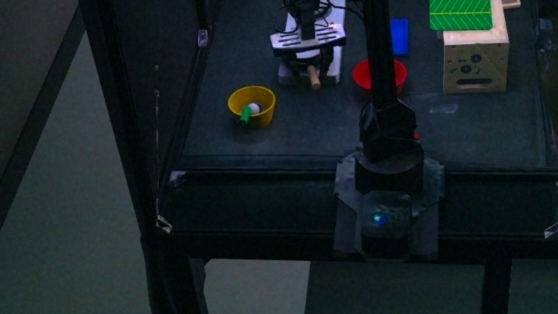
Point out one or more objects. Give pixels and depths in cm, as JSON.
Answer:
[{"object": "pan", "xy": [311, 75], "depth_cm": 210.9}, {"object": "wooden structure", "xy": [463, 62], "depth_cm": 206.6}]

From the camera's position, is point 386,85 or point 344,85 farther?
point 344,85

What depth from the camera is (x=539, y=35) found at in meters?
2.188

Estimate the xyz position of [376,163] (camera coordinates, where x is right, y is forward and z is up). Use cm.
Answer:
(17.7, 184.0, -1.3)

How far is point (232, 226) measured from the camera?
6.239 feet

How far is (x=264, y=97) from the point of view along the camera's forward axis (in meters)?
2.129

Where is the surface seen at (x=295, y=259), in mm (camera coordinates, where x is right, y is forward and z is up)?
(31, 1941, -197)

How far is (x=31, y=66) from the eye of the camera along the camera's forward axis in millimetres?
3286

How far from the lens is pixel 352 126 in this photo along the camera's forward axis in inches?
81.80

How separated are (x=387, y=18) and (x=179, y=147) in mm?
565

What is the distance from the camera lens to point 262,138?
2.075 m

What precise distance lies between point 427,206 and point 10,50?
1.726 metres

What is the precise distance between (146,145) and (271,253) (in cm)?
31.3

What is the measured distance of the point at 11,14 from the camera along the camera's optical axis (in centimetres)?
312.7

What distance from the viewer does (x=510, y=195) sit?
1.895m

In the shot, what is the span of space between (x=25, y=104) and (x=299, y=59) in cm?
137.2

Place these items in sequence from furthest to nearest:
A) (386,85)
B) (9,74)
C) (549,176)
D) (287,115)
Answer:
(9,74) → (287,115) → (549,176) → (386,85)

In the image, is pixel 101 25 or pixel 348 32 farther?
pixel 348 32
